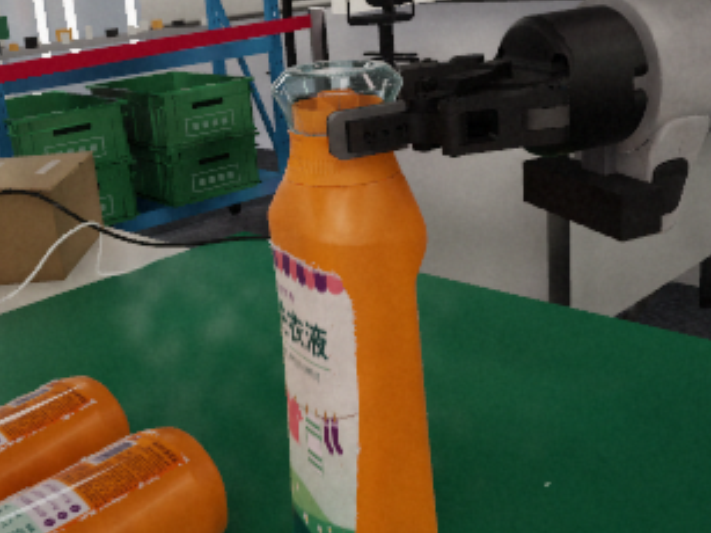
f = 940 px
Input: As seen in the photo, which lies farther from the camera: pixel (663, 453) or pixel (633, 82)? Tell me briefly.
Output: Pixel (663, 453) is further.
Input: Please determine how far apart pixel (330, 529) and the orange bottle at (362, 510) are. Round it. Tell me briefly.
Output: 3 centimeters or so.
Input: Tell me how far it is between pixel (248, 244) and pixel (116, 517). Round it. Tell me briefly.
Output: Close to 67 centimeters.
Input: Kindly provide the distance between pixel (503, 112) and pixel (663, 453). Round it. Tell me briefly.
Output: I'd say 34 centimeters.
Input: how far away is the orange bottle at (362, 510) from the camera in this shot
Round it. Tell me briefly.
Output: Roughly 47 centimeters from the viewpoint.
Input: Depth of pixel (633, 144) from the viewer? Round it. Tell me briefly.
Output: 50 centimeters or so.
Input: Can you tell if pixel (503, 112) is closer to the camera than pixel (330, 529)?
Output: Yep.
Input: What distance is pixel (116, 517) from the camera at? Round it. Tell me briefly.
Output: It's roughly 52 centimeters from the lens.
